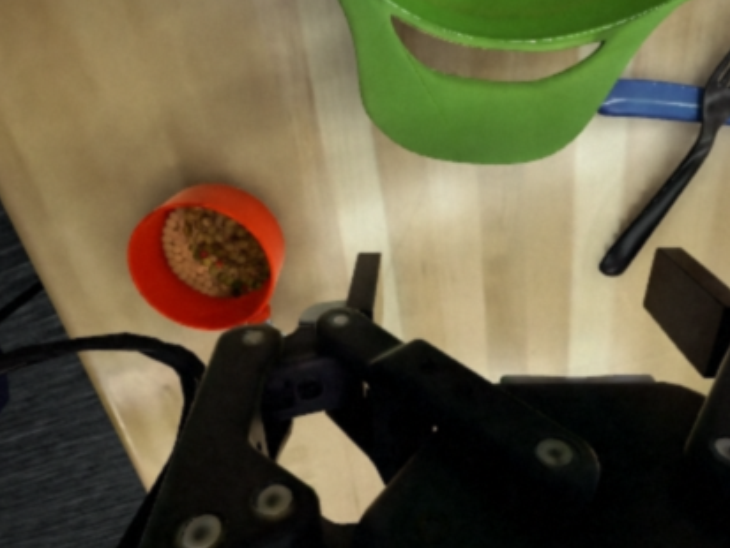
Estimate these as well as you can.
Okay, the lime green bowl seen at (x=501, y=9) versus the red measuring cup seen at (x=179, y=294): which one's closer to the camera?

The lime green bowl.

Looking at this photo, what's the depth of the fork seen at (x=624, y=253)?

27.8 cm.

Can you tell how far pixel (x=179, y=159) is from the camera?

26.8 cm.

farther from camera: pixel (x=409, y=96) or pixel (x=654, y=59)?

Pixel (x=654, y=59).

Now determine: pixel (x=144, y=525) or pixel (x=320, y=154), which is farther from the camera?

Pixel (x=320, y=154).

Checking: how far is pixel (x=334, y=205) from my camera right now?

27.7 cm.

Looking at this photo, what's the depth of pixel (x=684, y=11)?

22.6 cm.

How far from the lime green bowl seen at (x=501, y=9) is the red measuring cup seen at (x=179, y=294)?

21.7 cm.

